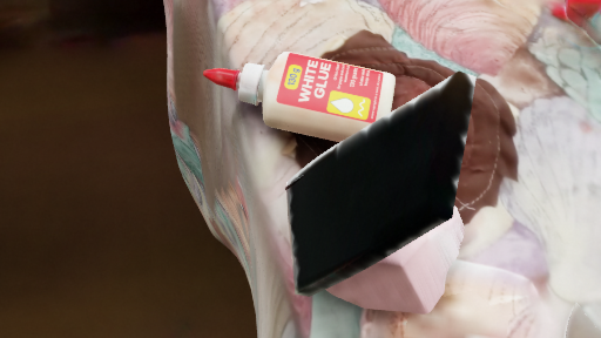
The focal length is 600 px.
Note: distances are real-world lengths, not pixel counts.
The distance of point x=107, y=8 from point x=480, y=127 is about one hundred six centimetres.
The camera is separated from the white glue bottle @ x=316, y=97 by forty-two centimetres.
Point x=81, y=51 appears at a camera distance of one hundred twenty-seven centimetres.
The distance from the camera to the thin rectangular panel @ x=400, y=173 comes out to thirty centimetres.
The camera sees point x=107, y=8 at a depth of one hundred thirty-one centimetres.
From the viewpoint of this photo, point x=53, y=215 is one hundred fourteen centimetres away.
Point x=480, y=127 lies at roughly forty-eight centimetres from the camera.
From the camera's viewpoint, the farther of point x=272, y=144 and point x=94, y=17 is point x=94, y=17.
